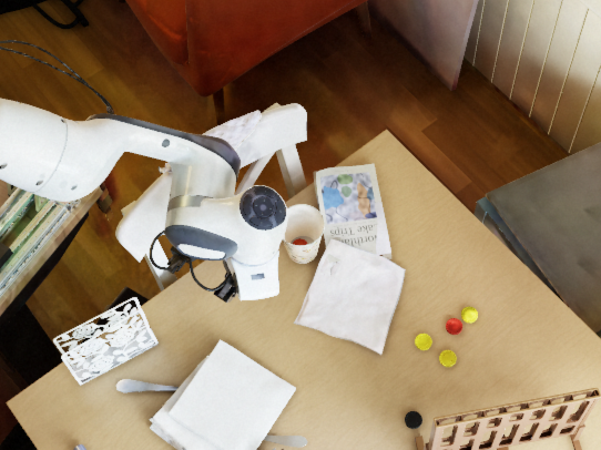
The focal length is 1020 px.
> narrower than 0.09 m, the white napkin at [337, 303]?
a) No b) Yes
a
